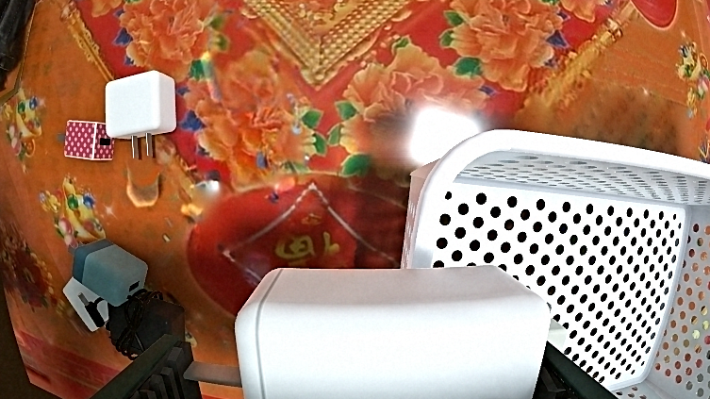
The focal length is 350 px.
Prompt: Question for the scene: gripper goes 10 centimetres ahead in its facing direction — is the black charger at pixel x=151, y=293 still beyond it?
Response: Yep

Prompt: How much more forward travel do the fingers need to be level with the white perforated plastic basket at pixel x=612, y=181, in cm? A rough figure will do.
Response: 9

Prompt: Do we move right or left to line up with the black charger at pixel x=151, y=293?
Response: left

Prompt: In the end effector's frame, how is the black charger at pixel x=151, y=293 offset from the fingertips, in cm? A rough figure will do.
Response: 14 to the left; 4 down; 15 forward

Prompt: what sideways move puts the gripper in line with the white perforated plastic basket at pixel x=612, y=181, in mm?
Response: 147 to the right

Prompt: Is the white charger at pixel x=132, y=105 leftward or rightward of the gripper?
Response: left

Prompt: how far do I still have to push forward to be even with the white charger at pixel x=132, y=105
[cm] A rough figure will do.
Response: 13

